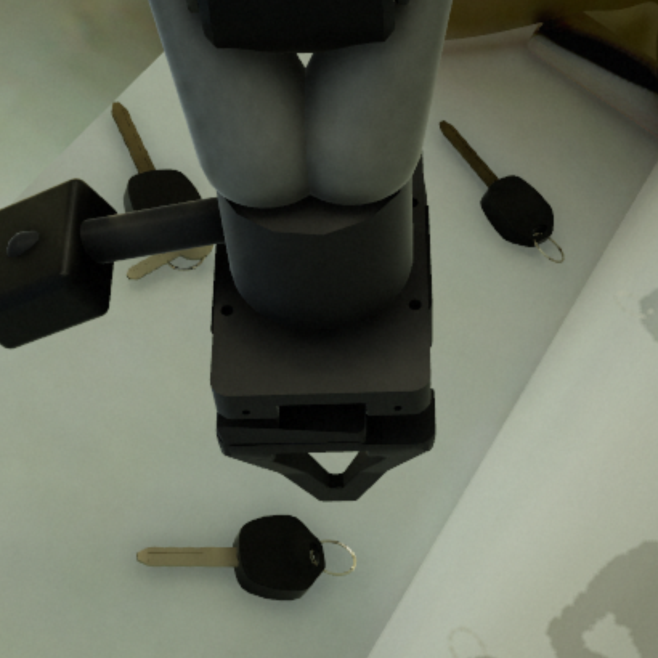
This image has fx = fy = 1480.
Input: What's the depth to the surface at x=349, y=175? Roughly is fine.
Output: approximately 16 inches
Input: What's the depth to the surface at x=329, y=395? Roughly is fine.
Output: approximately 17 inches
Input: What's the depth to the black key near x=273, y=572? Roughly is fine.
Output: approximately 23 inches
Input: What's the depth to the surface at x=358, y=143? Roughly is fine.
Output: approximately 16 inches
